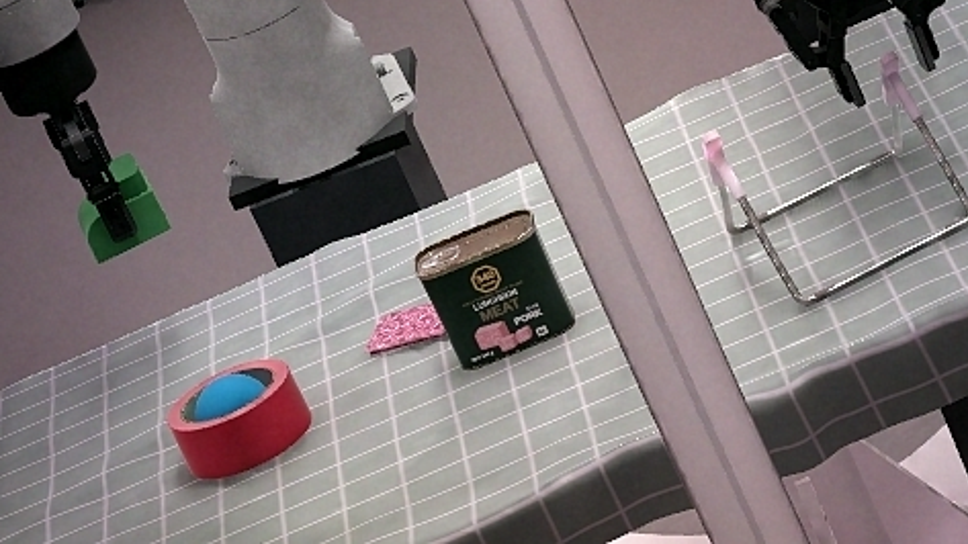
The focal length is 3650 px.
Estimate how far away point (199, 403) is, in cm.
276.8
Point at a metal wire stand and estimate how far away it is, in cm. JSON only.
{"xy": [895, 88], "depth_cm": 267.5}
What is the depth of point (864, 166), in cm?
279.9
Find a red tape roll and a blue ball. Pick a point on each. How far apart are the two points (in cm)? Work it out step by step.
Red tape roll: pixel (281, 401), depth ~ 275.8 cm
Blue ball: pixel (240, 389), depth ~ 276.0 cm
Gap in the image plane ~ 3.2 cm
Depth gap = 276.0 - 275.8 = 0.2 cm
Straight-line distance = sqrt(gap in the image plane**2 + depth gap**2) = sqrt(3.2**2 + 0.2**2) = 3.2 cm
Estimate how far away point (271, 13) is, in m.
3.185
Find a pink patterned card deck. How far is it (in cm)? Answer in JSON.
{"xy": [412, 318], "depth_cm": 287.5}
